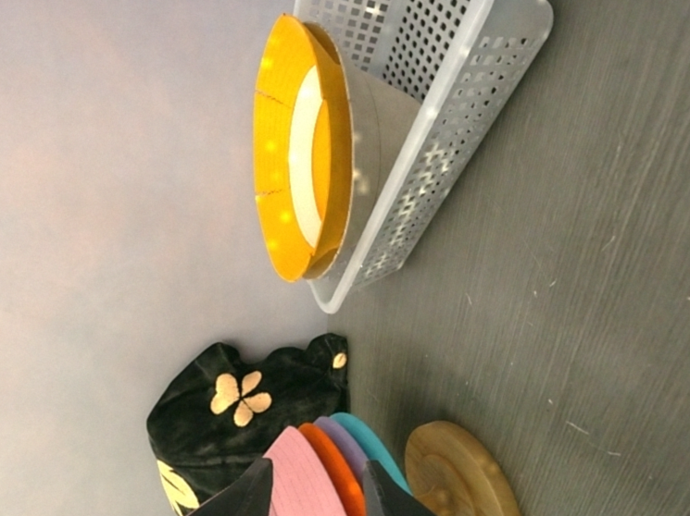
> Would you say the white plastic bin at (522, 12) is left or right of the gripper?
Right!
> Is pixel (628, 235) left or right of the gripper, and by how much?
Something like 19.4 centimeters right.
> gripper cam: up or down to line up with the white plastic bin at (522, 12)?
Head up to aim at the white plastic bin at (522, 12).
